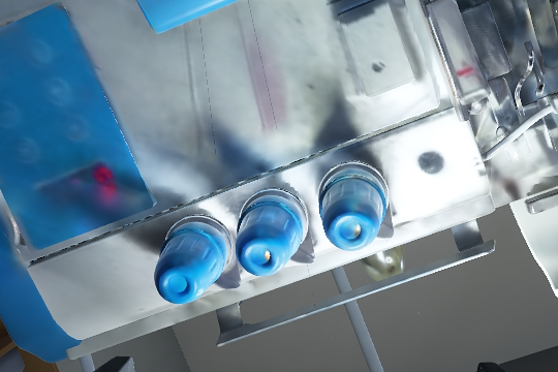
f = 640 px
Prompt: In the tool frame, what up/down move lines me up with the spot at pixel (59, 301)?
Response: Down: 6.7 cm

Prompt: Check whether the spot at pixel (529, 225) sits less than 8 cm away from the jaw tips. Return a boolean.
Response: False

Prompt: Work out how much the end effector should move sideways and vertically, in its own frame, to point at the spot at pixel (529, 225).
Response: Right: 8.1 cm / down: 3.7 cm

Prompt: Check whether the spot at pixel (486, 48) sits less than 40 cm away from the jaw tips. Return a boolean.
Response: True

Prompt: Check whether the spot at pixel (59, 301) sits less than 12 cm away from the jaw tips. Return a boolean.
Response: False

